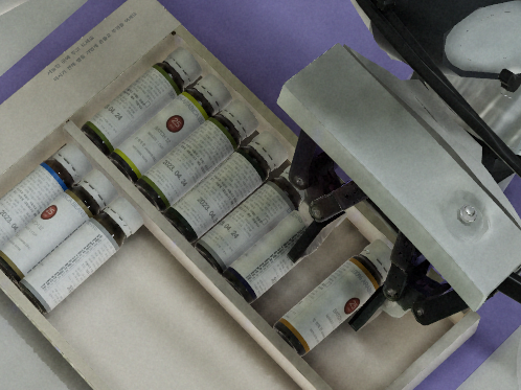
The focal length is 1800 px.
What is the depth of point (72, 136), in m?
1.046
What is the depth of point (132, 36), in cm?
106.6
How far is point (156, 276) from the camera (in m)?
1.035
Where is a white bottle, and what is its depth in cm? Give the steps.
Pixel: (21, 247)
Edge pixels: (34, 218), (58, 245)
Size in pixels = sqrt((58 - 34)^2 + (245 - 218)^2) = 36 px
True size ≈ 2.1 cm
Depth = focal length * true size / size in pixels = 1800 * 2.1 / 36 = 105.0 cm
